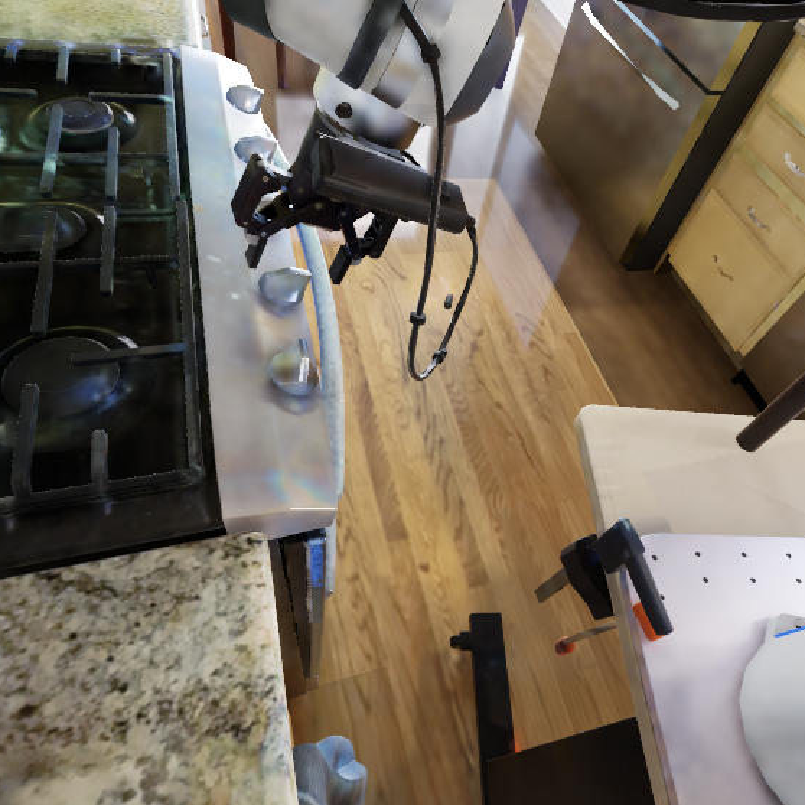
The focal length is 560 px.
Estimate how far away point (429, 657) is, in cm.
126.8
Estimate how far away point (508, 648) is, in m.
1.312
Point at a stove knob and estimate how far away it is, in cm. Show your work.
Location: (287, 286)
Opposite edges: (261, 277), (304, 291)
Apparent span = √((304 - 261)² + (291 - 277)²) = 45 px
Actual span ≈ 4.4 cm
Depth = focal length · actual span / apparent span = 560 · 4.4 / 45 = 54.8 cm
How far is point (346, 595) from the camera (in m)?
1.312
